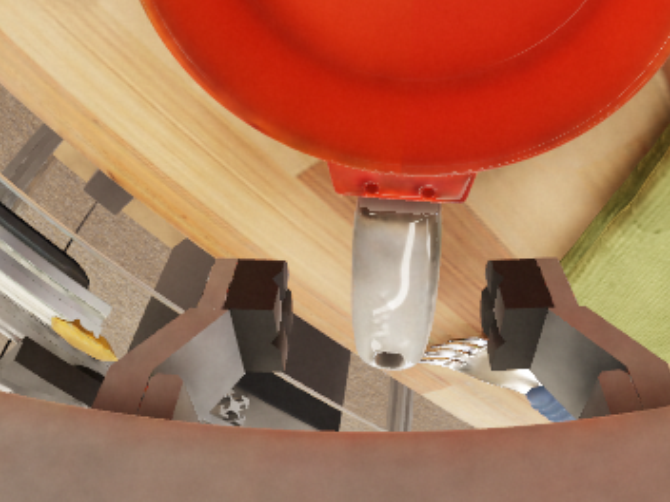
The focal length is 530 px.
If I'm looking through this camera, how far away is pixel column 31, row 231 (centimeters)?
21.0 cm.
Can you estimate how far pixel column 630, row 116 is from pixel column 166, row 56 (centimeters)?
10.9 cm.
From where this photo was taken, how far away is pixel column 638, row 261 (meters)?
0.122 m.
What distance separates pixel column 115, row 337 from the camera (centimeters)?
142.7 cm.
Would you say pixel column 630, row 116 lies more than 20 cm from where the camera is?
No.
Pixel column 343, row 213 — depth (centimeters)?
14.2 cm.
